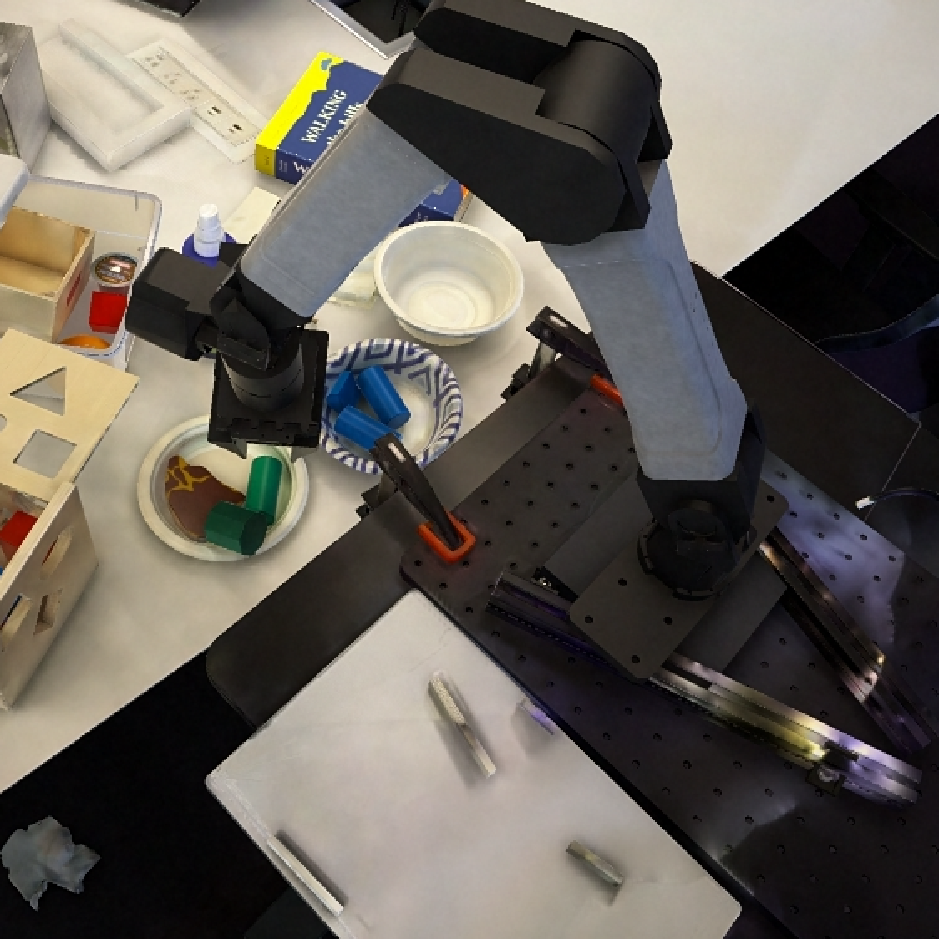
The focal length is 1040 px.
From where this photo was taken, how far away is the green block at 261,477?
94.0 centimeters

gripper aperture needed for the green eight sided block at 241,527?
5.3 centimeters

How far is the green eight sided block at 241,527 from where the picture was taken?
88.4 centimeters

